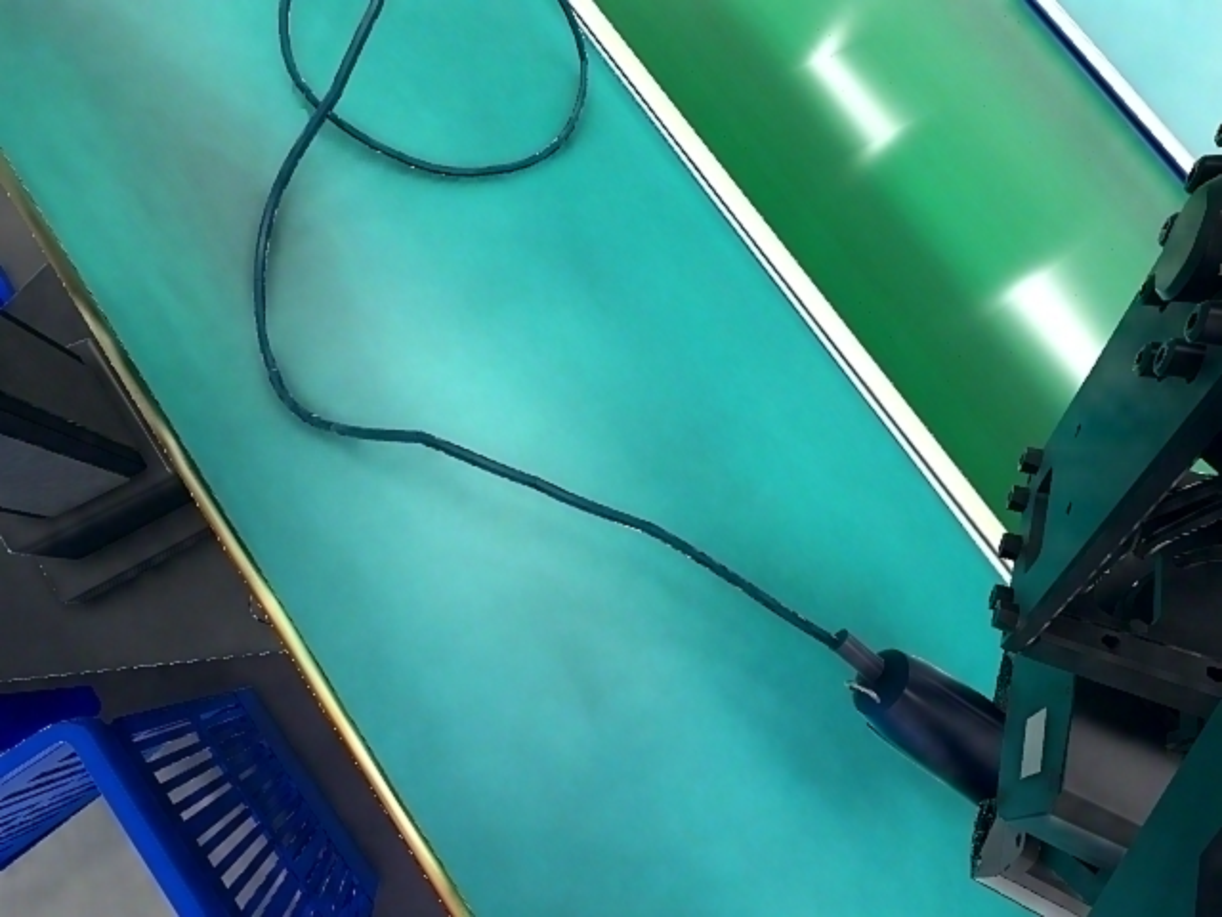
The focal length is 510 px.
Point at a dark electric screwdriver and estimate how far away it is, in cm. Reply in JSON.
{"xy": [923, 698], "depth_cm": 20.8}
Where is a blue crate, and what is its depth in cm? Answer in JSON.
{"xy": [125, 793], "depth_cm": 44.1}
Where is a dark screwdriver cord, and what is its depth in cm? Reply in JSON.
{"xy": [325, 113], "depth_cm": 27.0}
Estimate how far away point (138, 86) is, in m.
0.294
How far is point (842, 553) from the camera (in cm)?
32.4
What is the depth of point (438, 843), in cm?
23.5
